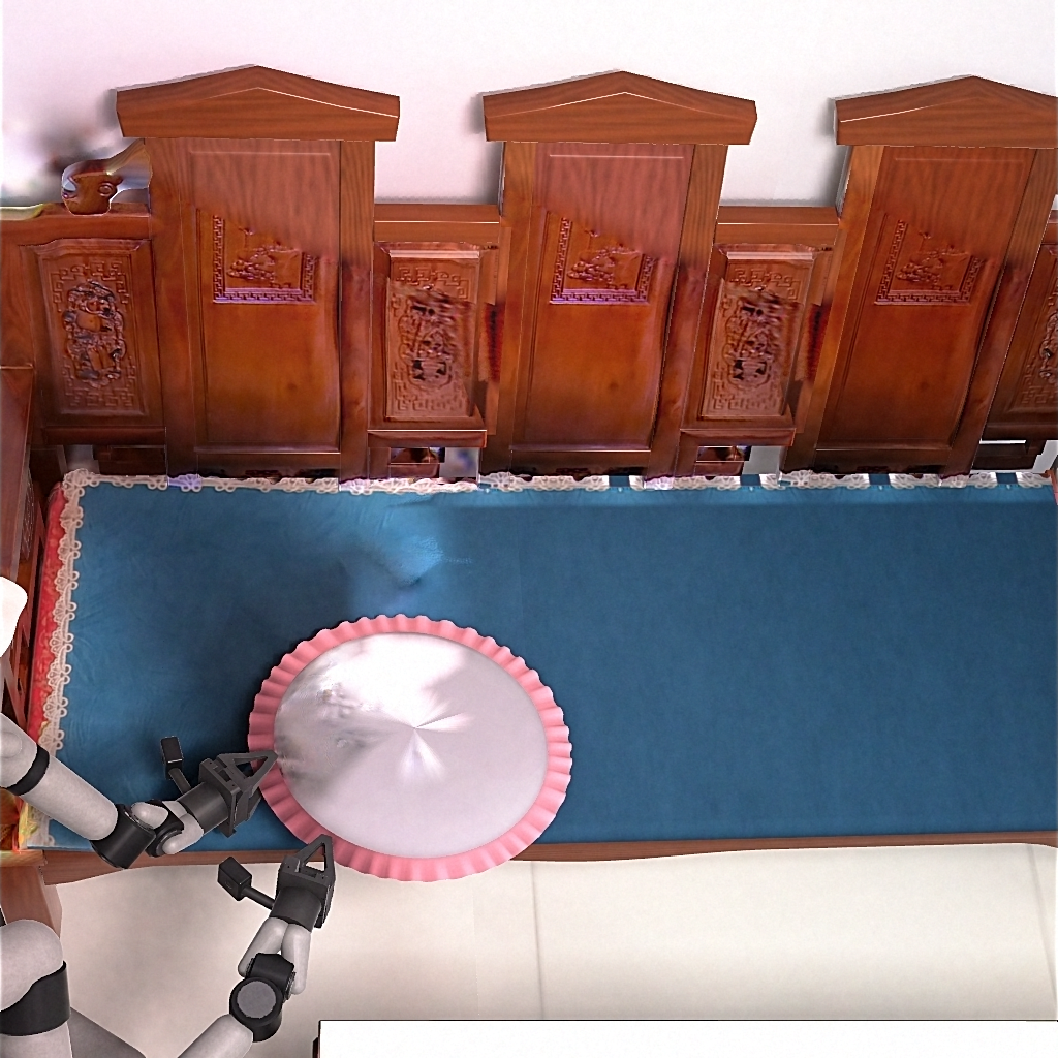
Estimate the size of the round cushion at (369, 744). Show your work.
Actual size ≈ 43.8 cm
Edges: (248, 734), (572, 762)
Apparent size = √((572 - 248)² + (762 - 734)²) = 325 px
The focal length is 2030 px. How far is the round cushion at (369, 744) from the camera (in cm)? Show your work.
Depth = focal length × actual size / apparent size = 2030 × 43.8 / 325 = 273.6 cm
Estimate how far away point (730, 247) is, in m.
2.74
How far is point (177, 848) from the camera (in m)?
2.53
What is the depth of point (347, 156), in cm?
258.3
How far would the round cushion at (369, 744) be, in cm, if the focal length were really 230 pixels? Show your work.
Depth = focal length × actual size / apparent size = 230 × 43.8 / 325 = 31.0 cm
